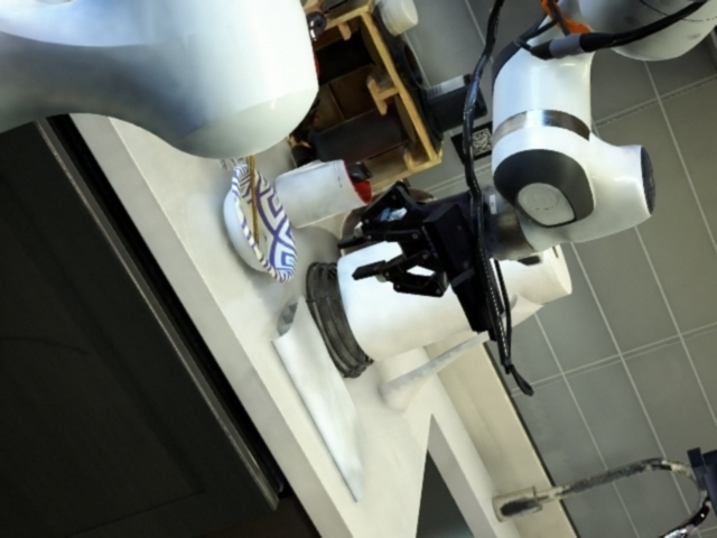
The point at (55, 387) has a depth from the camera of 1.29 meters.
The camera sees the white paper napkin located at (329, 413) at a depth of 1.40 meters.
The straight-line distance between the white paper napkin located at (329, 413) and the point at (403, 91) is 0.49 meters.
